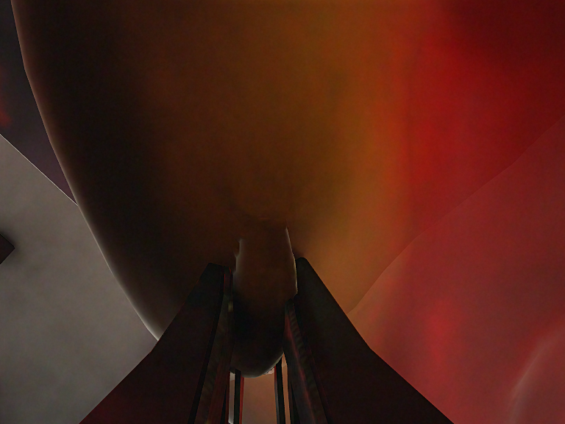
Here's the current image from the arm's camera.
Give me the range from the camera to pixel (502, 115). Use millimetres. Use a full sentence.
Pixel (502, 115) sits 119 mm from the camera.
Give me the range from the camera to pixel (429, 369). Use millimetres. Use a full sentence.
Pixel (429, 369) sits 152 mm from the camera.
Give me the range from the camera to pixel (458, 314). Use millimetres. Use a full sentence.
Pixel (458, 314) sits 143 mm from the camera.
